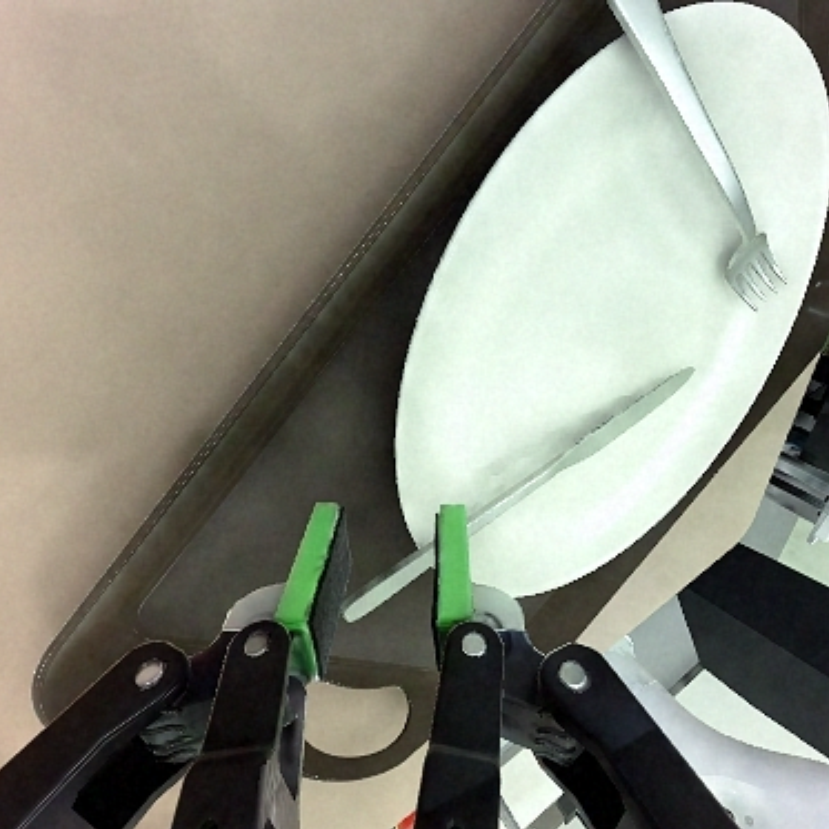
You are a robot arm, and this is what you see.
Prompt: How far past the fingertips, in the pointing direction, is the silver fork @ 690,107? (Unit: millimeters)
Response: 72 millimeters.

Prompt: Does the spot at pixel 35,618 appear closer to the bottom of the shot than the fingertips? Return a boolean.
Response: True.

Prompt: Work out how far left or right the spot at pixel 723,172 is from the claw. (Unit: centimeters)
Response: Right 11.4 centimeters.

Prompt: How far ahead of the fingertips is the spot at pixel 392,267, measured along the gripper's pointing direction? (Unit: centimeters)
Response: 4.7 centimeters.

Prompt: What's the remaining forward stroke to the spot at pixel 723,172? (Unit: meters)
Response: 0.085 meters.

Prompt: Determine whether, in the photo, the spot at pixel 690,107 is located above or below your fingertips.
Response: Above.

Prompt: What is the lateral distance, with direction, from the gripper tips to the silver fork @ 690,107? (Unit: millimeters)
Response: Right 90 millimeters.

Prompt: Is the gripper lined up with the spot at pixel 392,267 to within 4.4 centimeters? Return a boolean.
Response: False

